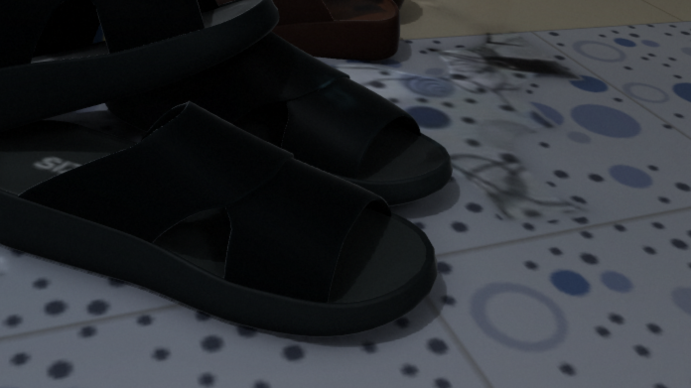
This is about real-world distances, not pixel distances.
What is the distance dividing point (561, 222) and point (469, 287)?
10.0cm

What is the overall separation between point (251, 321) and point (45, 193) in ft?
0.40

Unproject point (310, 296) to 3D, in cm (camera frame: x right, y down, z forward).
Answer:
(-1.7, 4.9, 33.9)

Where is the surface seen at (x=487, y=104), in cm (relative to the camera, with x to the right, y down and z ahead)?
(11.6, -7.3, 59.1)

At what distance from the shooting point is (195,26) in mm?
397

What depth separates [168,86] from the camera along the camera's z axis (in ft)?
1.54

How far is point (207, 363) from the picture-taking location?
0.33 meters

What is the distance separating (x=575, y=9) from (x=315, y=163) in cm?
50.8

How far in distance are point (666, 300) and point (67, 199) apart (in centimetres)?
33.1

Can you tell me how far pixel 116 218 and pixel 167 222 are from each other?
29 mm

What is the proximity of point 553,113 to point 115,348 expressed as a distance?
0.41 m

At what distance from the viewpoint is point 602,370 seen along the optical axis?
356 millimetres

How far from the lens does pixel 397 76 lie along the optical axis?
2.024 feet

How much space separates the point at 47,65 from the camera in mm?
387

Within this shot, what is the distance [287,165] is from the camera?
1.218 feet

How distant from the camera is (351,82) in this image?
0.47 m

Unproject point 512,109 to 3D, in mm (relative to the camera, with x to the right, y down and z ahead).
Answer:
(136, -68, 589)

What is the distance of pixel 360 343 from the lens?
1.154 ft
